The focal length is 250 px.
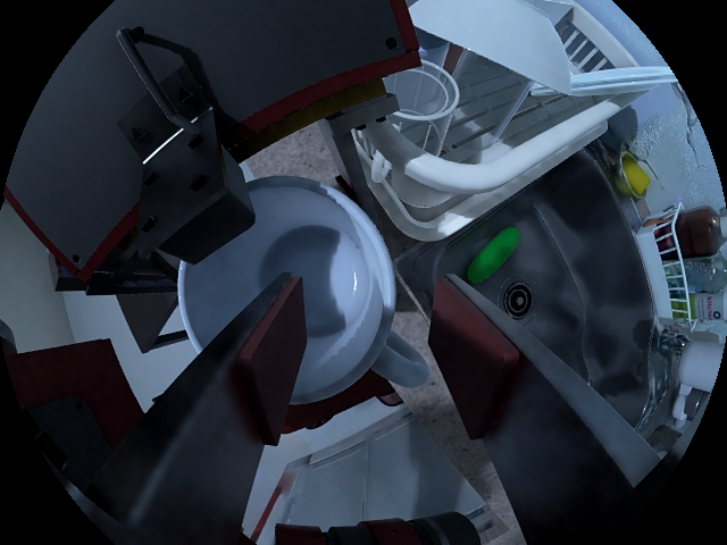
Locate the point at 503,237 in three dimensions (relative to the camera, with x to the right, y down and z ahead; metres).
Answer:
(0.274, -0.068, 0.442)

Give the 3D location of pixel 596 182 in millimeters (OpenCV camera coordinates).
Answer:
(397, -154, 283)

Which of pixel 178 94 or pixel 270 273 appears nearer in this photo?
pixel 178 94

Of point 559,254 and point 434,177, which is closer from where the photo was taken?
point 434,177

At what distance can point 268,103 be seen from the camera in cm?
5.8

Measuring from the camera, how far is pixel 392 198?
22.6cm

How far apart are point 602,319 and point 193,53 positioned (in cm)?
71.2

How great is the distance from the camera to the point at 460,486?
0.481 m

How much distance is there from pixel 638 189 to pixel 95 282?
108.9cm

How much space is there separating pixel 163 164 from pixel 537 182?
0.540m

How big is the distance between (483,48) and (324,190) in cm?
13.3

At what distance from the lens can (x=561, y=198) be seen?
1.258 feet

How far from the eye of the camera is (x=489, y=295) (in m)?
0.473

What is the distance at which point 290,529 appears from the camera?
0.320 ft

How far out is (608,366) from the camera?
36.3cm

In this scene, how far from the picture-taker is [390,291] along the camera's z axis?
7.7 cm

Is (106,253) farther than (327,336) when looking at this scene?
No
